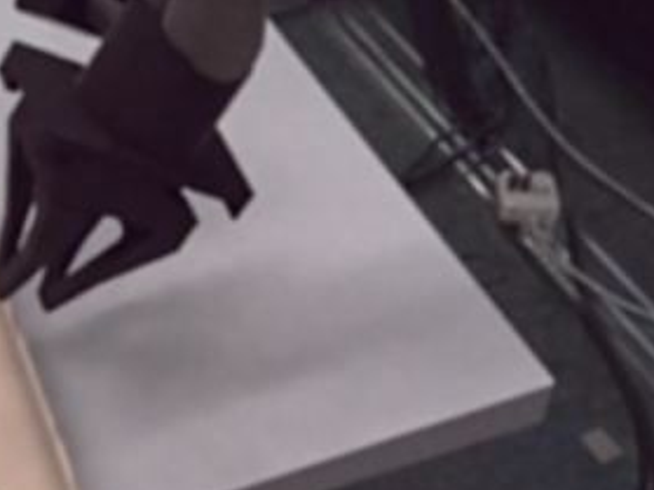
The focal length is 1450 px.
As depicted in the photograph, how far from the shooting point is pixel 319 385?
64.8cm

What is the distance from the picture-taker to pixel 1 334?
0.644 metres

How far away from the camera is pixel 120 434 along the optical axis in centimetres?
61.8

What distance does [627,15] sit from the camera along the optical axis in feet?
6.403

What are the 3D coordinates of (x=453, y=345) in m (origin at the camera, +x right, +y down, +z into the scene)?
(0.058, 0.046, 0.671)

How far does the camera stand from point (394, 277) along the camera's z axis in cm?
70.2

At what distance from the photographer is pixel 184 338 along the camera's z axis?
663 mm

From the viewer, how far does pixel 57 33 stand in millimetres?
829

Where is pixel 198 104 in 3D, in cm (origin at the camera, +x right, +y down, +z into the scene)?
(-5.0, -5.4, 56.4)

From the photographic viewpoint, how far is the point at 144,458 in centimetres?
61.0

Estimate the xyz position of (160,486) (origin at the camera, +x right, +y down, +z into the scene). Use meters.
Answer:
(-0.069, 0.101, 0.599)

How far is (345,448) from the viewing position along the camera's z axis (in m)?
0.622
